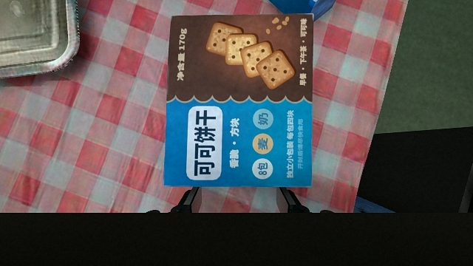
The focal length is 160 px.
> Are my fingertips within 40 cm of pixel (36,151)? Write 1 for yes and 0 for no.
1
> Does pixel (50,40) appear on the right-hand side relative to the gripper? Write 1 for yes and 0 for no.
0
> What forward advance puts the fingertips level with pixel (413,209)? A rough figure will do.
Approximately 5 cm.
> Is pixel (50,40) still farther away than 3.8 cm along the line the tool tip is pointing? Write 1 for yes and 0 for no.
1
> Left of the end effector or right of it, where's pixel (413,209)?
Right.
